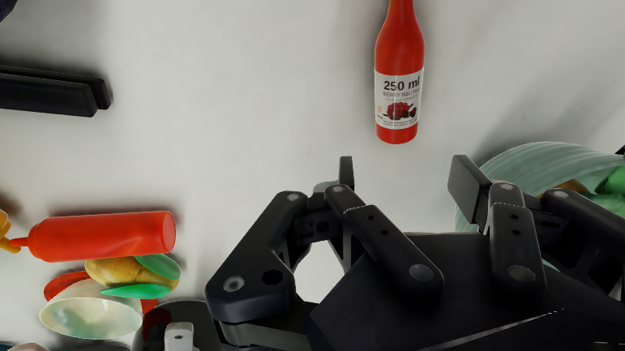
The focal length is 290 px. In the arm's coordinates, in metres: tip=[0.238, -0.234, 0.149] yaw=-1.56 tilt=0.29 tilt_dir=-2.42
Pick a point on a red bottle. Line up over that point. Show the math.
Red bottle: at (402, 119)
Spot straight below the gripper: (364, 102)
Error right in the picture: about 0.019 m
Error up in the picture: about 0.001 m
Picture right, in the arm's axes = (cos(yaw), sin(yaw)) = (cos(-1.56), sin(-1.56)) = (0.011, -1.000)
Picture up, in the arm's axes = (-sin(yaw), cos(yaw)) = (1.000, 0.011)
Move = error right * picture right + error up * picture up = 0.019 * (0.011, -1.000) + 0.001 * (1.000, 0.011) = (0.001, -0.019) m
Goal = tip + move = (0.238, -0.234) + (0.001, -0.019) = (0.239, -0.253) m
Length of the move = sqrt(0.001^2 + (-0.019)^2) = 0.019 m
Lined up to begin with (within 0.02 m)? 0.019 < 0.02, so yes
